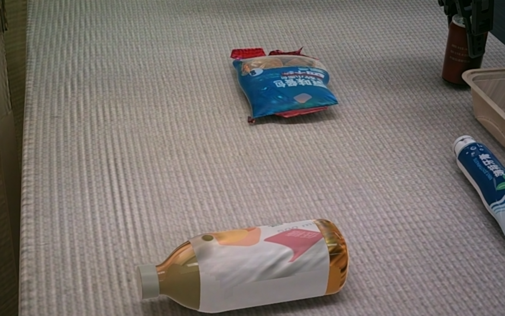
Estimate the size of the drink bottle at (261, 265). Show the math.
True span ≈ 16.9 cm
Endpoints: (158, 279), (348, 254)
Span in the image = √((348 − 158)² + (279 − 254)²) = 192 px
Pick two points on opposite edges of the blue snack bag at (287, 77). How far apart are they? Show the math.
True span ≈ 12.3 cm
Endpoints: (240, 87), (327, 69)
Span in the image = √((327 − 240)² + (87 − 69)²) = 89 px
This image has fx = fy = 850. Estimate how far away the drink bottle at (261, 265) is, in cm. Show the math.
Distance from the camera = focal length × true span ÷ span in the image = 850 × 16.9 ÷ 192 = 74.8 cm
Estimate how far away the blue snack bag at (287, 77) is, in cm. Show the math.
Distance from the camera = focal length × true span ÷ span in the image = 850 × 12.3 ÷ 89 = 117.5 cm
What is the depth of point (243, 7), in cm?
141.2
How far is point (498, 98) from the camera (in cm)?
111.9
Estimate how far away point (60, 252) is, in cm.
82.5
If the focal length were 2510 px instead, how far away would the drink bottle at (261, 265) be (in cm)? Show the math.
Distance from the camera = focal length × true span ÷ span in the image = 2510 × 16.9 ÷ 192 = 220.9 cm
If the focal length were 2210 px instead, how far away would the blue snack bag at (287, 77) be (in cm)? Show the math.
Distance from the camera = focal length × true span ÷ span in the image = 2210 × 12.3 ÷ 89 = 305.4 cm
